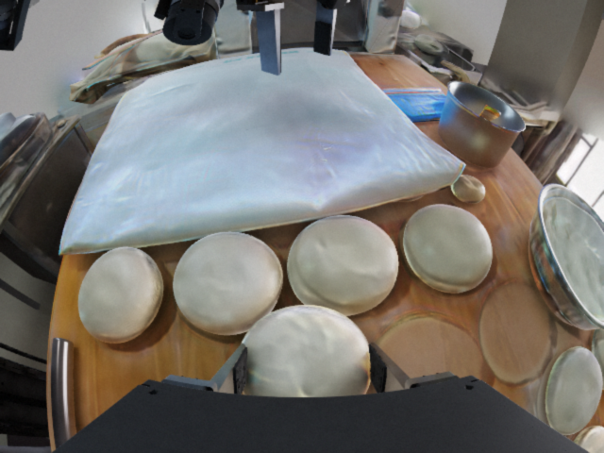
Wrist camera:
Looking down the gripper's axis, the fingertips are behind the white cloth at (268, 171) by 7 cm.
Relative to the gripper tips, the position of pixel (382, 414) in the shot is lower.
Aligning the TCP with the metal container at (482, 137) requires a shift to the right.
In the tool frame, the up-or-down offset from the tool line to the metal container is 23 cm up.
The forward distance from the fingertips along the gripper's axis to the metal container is 9 cm.
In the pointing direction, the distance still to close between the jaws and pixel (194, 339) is 2 cm.
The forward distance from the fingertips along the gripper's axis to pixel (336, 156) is 8 cm.
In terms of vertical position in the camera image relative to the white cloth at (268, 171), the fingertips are further down.
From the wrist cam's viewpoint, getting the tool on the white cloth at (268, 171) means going up.
